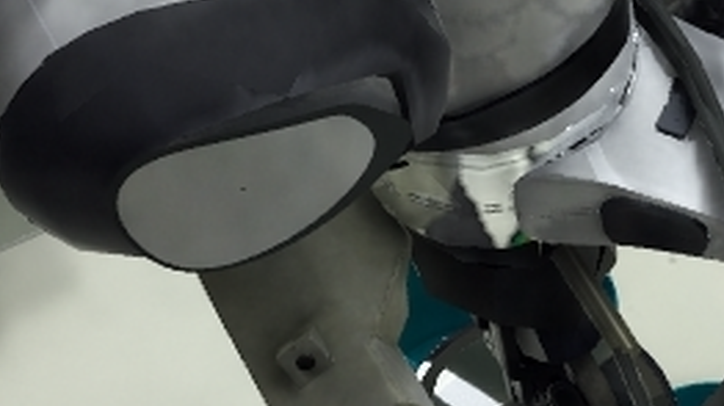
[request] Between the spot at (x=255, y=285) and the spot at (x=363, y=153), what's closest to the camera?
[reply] spot at (x=363, y=153)
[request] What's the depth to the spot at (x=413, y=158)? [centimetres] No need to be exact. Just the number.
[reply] 47
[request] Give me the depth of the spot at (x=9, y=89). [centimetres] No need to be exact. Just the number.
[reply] 40
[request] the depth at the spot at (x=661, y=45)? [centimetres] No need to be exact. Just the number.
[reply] 49
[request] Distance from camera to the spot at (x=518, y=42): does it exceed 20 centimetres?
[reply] Yes
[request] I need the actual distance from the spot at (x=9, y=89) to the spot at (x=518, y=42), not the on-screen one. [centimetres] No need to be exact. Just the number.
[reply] 12
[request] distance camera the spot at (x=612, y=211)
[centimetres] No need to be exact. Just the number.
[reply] 48
